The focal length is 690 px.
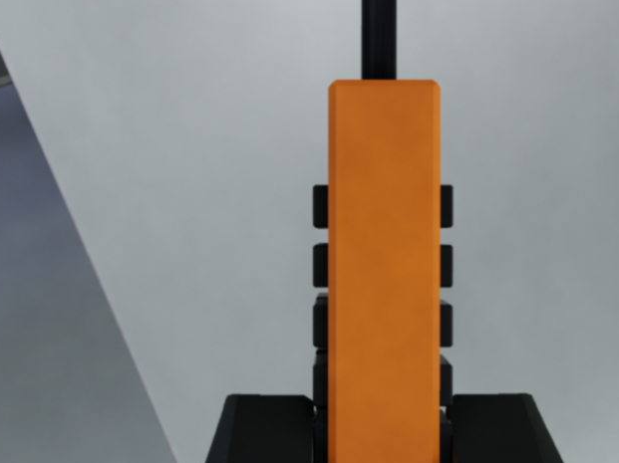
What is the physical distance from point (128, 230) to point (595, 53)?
0.197 metres

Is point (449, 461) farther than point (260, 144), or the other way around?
point (260, 144)

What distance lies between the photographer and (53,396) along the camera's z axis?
107.0 centimetres

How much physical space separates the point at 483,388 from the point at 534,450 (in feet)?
0.616

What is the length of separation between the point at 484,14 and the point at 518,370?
0.141m

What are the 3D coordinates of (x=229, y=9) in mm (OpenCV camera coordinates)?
(-31, -87, 275)

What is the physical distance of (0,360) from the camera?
3.525ft

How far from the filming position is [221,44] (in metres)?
0.275

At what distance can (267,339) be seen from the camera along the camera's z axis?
26.9cm

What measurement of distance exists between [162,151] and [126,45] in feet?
0.146

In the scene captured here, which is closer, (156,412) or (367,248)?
(367,248)

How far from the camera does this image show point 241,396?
95 millimetres

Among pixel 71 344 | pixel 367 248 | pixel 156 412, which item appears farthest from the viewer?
pixel 71 344

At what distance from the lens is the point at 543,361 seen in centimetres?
26.5

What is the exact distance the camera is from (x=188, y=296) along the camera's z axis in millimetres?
270

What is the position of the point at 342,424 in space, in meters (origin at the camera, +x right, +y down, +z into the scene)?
(0.004, 0.024, 0.085)

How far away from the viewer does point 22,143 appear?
1090 mm
